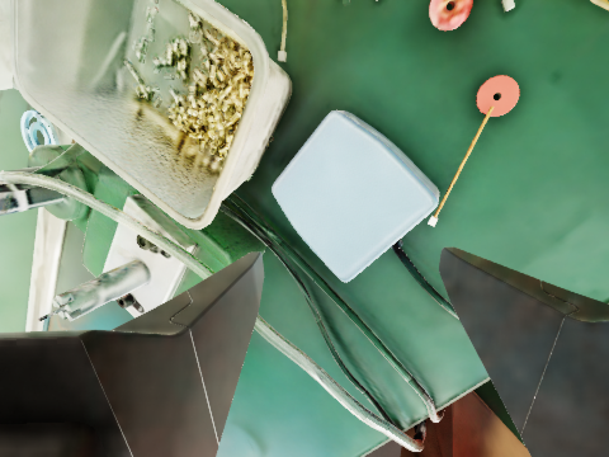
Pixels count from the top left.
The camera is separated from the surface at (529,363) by 2.6 inches.
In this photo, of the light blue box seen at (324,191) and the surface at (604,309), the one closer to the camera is the surface at (604,309).
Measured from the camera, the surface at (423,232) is 7.6 inches away.
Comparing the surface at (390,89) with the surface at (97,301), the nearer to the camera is the surface at (390,89).
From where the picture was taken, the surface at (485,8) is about 5.8 inches away.
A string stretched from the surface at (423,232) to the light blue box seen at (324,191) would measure 2.8 inches.
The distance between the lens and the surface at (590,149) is 5.7 inches.
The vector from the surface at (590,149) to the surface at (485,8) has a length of 3.5 inches.
